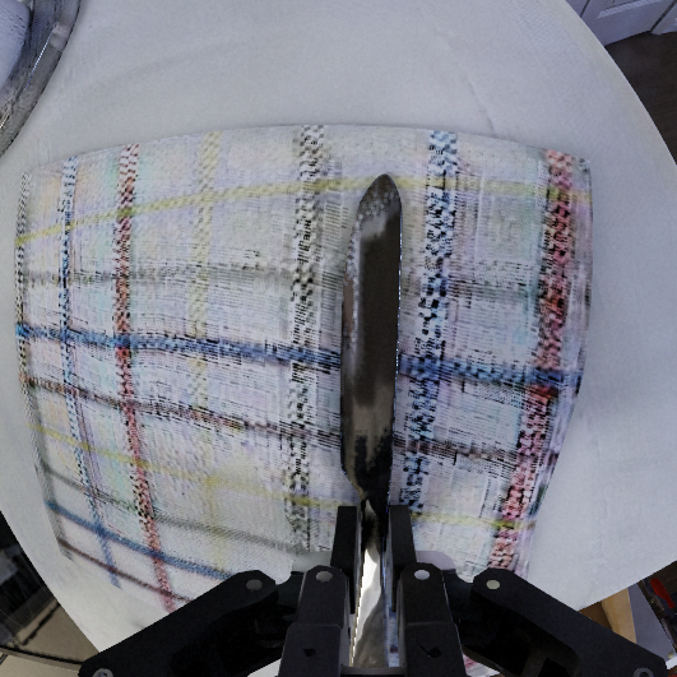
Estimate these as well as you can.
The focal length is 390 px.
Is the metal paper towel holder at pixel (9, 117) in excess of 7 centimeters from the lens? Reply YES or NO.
YES

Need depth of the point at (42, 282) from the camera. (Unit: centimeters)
17.2

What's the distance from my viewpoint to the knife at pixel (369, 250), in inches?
5.0

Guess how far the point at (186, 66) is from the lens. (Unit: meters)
0.143

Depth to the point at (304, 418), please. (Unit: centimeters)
14.5

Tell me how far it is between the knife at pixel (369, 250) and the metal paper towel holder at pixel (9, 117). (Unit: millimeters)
244

